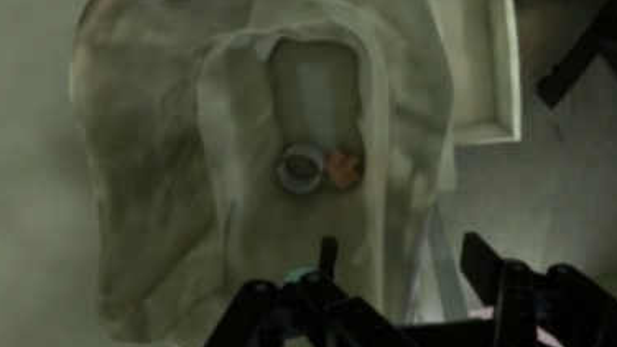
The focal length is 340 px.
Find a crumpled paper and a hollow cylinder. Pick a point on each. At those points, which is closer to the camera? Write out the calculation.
Crumpled paper: pixel (344, 168), depth: about 39.4 cm
Hollow cylinder: pixel (293, 183), depth: about 43.4 cm
Depths: 39.4 < 43.4
Closer to the camera: crumpled paper
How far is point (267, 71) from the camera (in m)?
0.38
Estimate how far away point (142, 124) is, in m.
0.17
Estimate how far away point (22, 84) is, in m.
0.14
